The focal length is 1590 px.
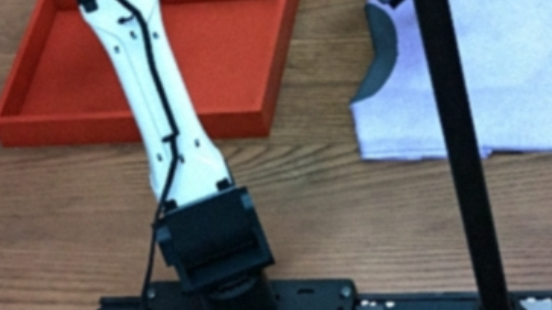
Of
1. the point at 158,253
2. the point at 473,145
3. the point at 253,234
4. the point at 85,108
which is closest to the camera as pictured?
the point at 473,145

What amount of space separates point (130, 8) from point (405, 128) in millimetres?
412

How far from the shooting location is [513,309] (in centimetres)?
136.6

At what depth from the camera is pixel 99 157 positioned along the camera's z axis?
5.461 ft

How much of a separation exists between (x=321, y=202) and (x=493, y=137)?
0.18 metres

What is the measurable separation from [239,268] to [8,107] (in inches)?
17.41

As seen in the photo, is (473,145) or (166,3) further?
(166,3)

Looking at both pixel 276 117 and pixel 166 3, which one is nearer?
pixel 276 117

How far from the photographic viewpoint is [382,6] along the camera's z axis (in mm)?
1719

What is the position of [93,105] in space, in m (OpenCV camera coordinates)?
(-0.195, -0.053, 1.715)

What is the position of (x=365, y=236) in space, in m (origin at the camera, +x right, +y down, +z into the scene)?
(0.085, 0.077, 1.507)

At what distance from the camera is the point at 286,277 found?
149.5 centimetres

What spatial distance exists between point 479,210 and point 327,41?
0.50m

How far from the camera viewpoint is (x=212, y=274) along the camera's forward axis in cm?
137.7

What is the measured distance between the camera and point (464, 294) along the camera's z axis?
1412 mm

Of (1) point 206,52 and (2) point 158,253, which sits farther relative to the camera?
(1) point 206,52

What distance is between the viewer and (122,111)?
1.65m

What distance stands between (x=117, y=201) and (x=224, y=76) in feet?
0.62

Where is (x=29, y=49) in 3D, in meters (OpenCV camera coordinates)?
(-0.271, -0.116, 1.763)

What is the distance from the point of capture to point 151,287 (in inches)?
58.25

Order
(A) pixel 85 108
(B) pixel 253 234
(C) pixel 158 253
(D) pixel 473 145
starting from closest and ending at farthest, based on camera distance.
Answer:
(D) pixel 473 145, (B) pixel 253 234, (C) pixel 158 253, (A) pixel 85 108

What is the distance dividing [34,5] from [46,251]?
15.40 inches

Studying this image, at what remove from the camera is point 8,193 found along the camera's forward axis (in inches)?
65.27
